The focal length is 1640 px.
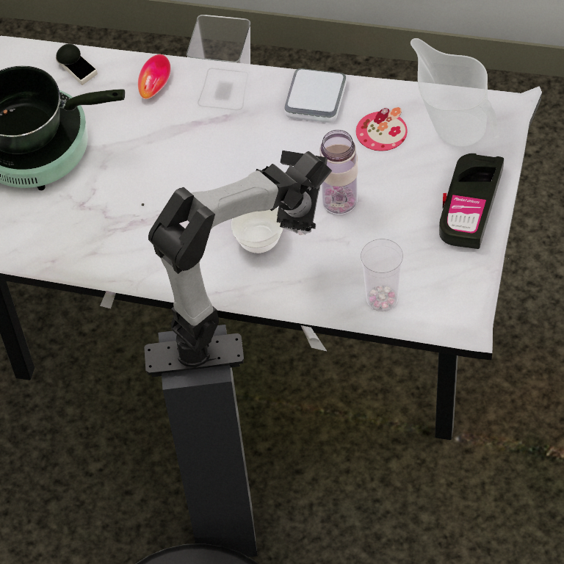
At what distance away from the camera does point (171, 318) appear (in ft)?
14.362

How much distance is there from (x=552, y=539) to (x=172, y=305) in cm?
116.4

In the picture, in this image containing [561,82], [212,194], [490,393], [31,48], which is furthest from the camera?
[561,82]

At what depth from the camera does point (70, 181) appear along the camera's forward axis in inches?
143.16

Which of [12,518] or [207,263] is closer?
[207,263]

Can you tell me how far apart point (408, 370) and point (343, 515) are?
0.451m

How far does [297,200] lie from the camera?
3.176m

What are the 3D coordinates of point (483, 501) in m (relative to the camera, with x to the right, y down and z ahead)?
(0.493, 0.536, 4.012)

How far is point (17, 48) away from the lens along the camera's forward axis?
3.880 m

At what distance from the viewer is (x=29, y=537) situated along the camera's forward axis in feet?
13.195

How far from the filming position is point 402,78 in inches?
190.24

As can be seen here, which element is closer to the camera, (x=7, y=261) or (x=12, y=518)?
(x=7, y=261)

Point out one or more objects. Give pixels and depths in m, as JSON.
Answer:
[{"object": "red patterned coaster", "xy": [382, 132], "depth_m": 3.665}, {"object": "clear square container", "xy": [217, 56], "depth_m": 3.780}, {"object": "clear cup", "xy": [378, 274], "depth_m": 3.265}, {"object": "purple bottle", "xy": [342, 187], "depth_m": 3.460}, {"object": "clear measuring jug", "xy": [451, 111], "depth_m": 3.506}, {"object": "black tool case", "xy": [470, 191], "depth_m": 3.510}]

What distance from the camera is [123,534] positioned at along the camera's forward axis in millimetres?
4012

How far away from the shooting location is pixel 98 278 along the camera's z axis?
3476 mm

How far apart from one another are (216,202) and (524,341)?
58.77 inches

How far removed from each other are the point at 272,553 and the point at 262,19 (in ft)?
5.531

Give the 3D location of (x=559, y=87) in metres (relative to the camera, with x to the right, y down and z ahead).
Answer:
(0.808, -0.568, 4.779)
